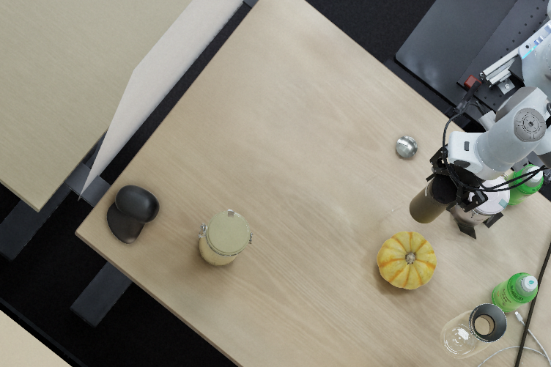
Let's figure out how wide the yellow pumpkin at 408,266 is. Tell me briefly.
The real width of the yellow pumpkin at 408,266 is roughly 0.4 ft.
